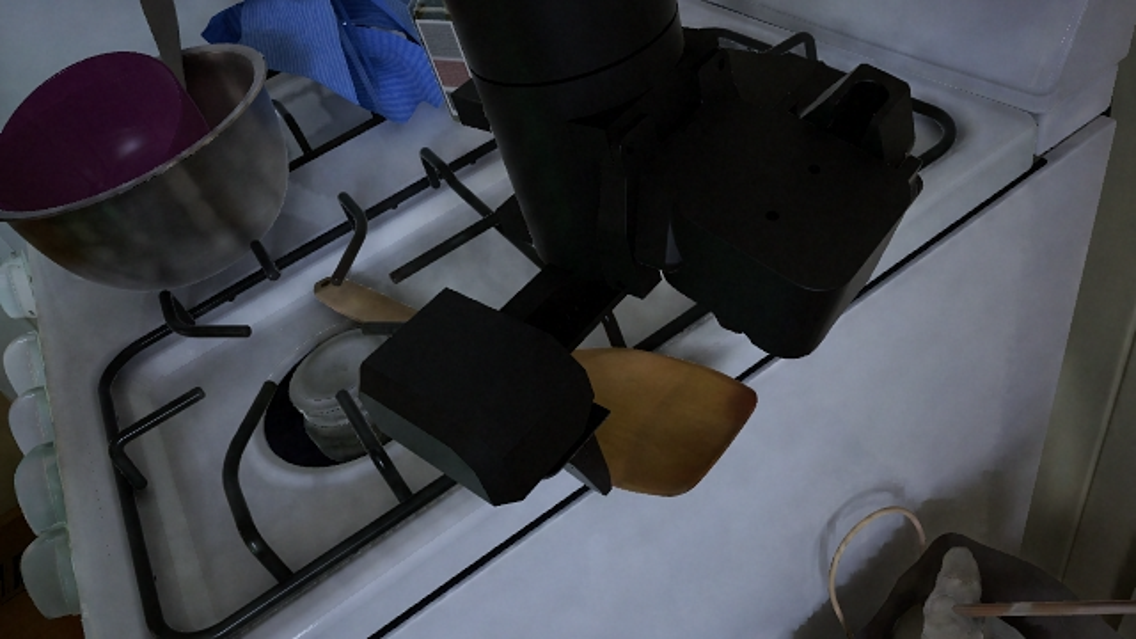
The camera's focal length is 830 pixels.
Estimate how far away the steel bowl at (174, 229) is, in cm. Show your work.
Actual size: about 14.5 cm
Edge pixels: (74, 273), (271, 102)
Size in the image = sqrt((271 - 74)^2 + (273 - 102)^2) = 261 px
Depth = focal length * actual size / size in the image = 830 * 14.5 / 261 = 46.1 cm
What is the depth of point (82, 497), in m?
0.407
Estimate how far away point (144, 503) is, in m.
0.405
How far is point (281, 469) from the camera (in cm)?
41.6
